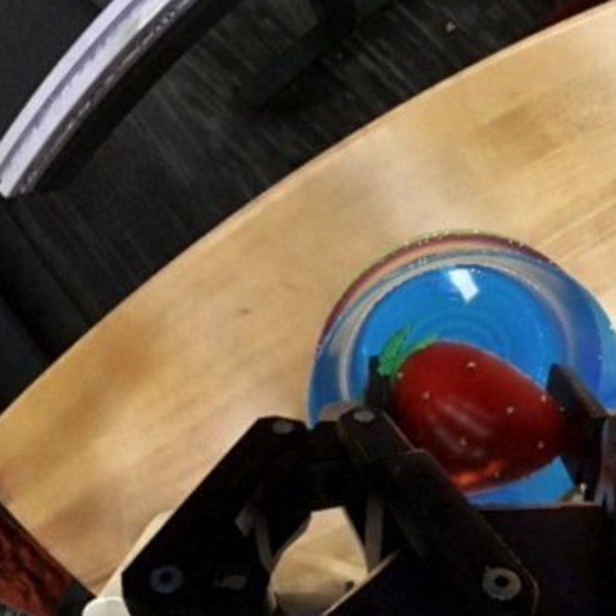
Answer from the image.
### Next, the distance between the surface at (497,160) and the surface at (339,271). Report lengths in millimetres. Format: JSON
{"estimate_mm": 92}

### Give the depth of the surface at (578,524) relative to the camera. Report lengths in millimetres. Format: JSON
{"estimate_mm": 78}

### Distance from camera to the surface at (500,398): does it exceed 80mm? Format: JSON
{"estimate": true}

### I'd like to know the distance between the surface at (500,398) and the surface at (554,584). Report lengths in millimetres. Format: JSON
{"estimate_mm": 61}

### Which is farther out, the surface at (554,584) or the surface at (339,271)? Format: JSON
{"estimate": "surface at (339,271)"}

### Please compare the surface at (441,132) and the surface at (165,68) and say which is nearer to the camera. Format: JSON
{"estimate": "surface at (441,132)"}

